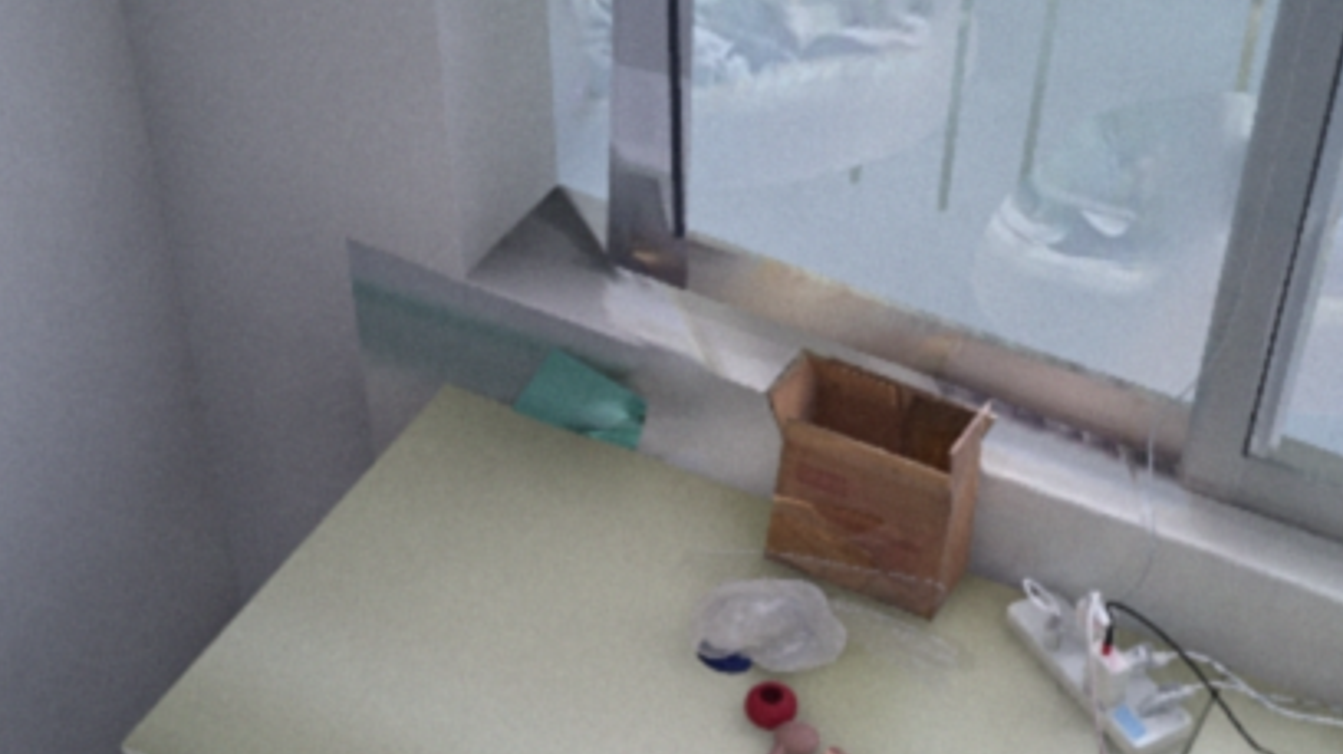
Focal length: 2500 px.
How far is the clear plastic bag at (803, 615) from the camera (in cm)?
240.9
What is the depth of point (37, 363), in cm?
269.4
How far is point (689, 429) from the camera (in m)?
2.62
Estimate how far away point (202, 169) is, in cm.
273.2
